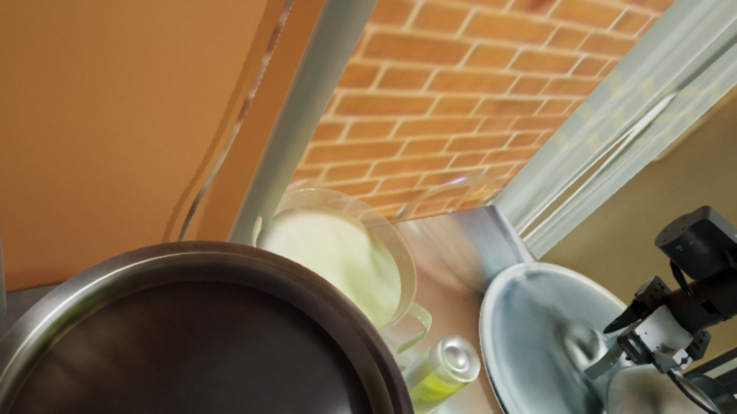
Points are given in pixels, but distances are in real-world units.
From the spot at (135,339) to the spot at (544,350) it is 556 mm.
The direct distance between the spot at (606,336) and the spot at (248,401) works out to 620 mm.
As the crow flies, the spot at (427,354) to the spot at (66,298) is 362 mm.
